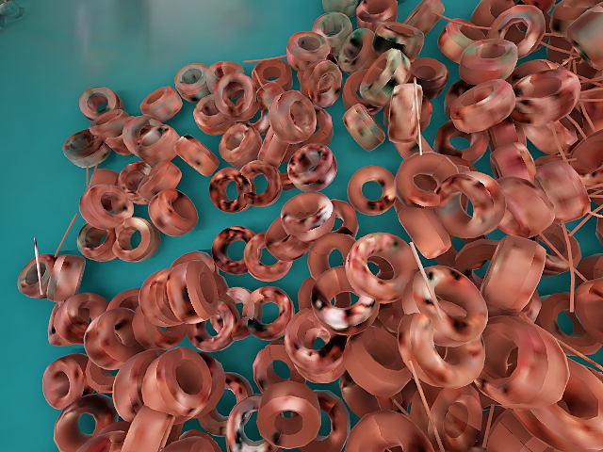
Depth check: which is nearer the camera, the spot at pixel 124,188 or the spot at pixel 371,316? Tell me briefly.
It looks like the spot at pixel 371,316 is nearer.
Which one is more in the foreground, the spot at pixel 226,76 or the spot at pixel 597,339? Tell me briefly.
Going with the spot at pixel 597,339.
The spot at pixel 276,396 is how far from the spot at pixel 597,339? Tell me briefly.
About 5.1 in, straight-line.
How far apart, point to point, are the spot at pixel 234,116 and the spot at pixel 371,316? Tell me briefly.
Estimated: 5.3 in.
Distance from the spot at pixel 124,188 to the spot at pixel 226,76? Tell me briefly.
Looks like 3.6 in.
